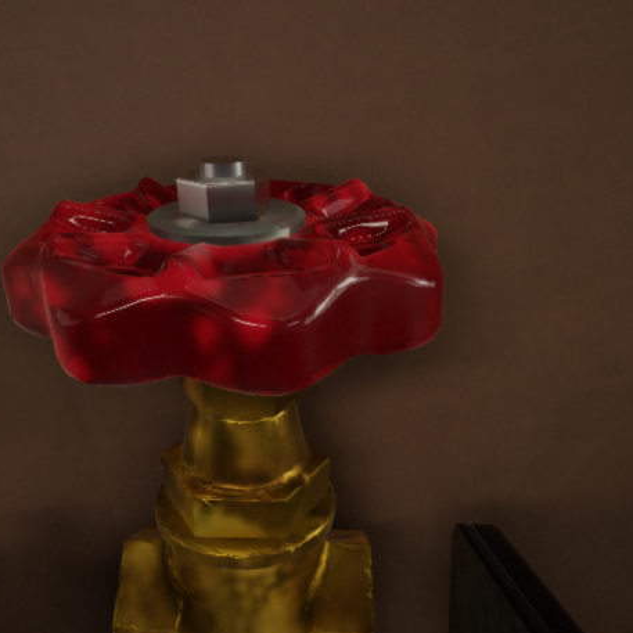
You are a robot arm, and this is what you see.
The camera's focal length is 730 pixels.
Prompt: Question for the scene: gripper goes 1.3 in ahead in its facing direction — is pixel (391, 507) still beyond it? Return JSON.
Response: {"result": false}

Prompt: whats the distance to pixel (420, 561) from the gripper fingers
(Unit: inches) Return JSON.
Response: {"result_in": 1.4}

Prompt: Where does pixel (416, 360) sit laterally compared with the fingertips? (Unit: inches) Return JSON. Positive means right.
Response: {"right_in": 1.3}

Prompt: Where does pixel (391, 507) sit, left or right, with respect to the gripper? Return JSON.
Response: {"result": "right"}

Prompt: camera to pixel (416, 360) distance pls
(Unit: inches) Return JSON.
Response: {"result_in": 4.8}

